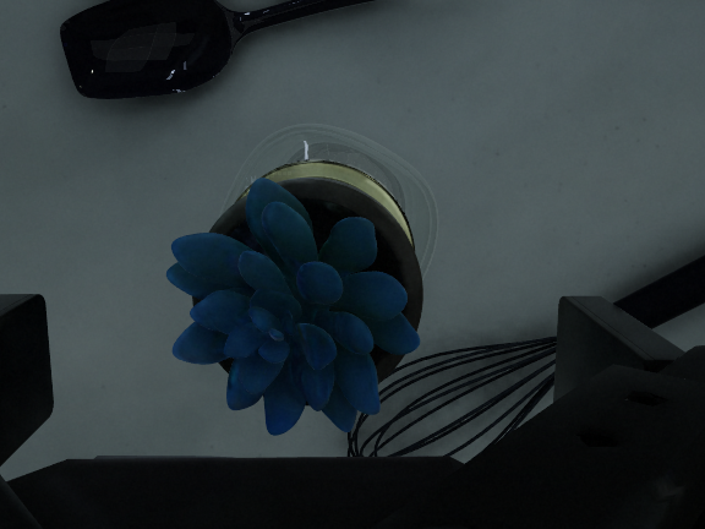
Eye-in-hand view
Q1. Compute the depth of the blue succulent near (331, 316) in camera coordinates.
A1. 17.7 cm from the camera.

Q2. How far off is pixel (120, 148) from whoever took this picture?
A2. 41.1 cm from the camera.

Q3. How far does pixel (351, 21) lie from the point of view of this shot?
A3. It's roughly 39.6 cm from the lens.

